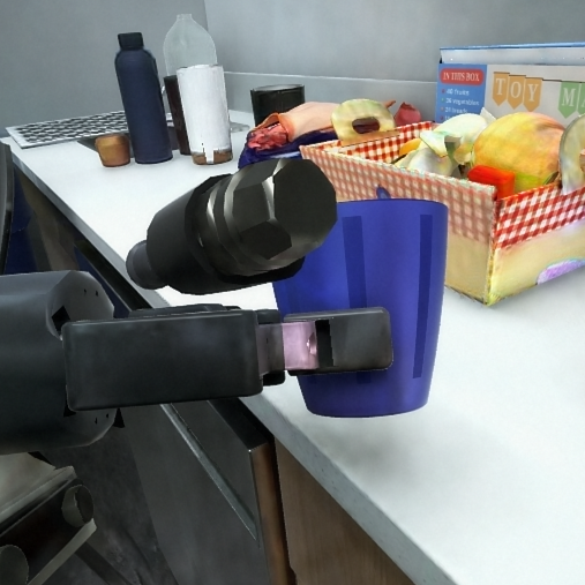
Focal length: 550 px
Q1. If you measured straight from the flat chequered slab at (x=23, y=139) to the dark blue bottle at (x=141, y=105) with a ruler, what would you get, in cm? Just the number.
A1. 60.5

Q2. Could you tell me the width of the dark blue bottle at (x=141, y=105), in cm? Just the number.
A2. 7.0

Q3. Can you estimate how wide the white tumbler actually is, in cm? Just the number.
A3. 7.6

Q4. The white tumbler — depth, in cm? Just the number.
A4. 95.2

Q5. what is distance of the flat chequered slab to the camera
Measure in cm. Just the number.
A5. 140.4

